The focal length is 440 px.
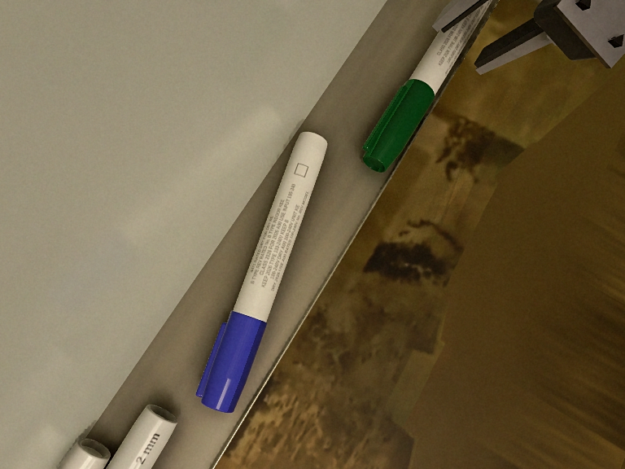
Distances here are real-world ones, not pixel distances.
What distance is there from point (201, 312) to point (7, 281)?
0.122 m

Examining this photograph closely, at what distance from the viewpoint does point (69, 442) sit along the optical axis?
0.182 metres

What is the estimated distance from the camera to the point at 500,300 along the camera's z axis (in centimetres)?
103.8

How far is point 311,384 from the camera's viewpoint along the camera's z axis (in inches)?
38.51

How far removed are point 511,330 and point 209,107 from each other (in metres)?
1.052

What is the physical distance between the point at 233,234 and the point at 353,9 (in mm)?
124

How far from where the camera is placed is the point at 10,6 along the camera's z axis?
0.063 m

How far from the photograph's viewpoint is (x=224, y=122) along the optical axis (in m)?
0.148

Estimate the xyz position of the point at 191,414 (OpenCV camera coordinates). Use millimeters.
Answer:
(-56, 83, 200)

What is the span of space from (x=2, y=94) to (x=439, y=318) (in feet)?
3.407

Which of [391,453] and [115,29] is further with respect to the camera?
[391,453]

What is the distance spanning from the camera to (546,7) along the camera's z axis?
13.7 centimetres

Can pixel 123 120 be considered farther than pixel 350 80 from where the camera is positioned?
No

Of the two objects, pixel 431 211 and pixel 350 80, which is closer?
pixel 350 80

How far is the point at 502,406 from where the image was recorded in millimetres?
979

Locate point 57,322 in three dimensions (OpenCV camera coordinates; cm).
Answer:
(-7.1, 2.5, 12.1)

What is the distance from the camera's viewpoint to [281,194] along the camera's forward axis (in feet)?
0.694
